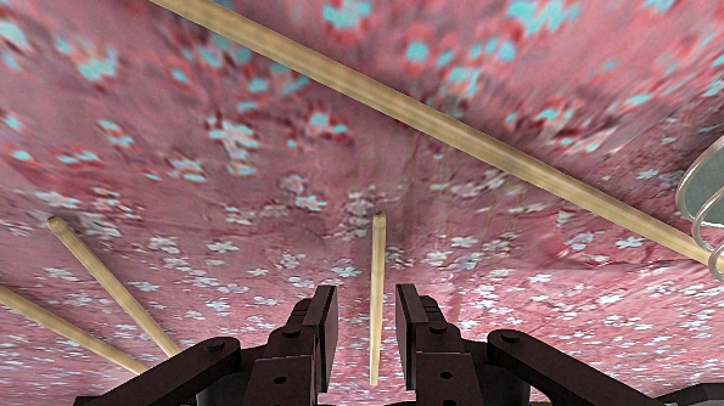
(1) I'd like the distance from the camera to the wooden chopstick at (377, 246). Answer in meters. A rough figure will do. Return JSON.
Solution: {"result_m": 0.16}
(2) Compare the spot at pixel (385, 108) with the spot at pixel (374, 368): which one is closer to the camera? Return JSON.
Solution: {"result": "spot at pixel (385, 108)"}
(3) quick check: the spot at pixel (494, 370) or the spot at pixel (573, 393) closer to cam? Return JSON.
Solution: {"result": "spot at pixel (573, 393)"}
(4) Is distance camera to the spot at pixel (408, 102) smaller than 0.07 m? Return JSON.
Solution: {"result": false}
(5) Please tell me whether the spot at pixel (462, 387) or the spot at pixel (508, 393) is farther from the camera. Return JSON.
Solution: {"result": "spot at pixel (508, 393)"}
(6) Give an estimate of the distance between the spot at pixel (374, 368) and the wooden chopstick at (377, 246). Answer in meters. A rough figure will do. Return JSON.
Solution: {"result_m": 0.19}
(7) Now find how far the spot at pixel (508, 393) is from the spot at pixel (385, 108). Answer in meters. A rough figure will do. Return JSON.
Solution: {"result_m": 0.08}
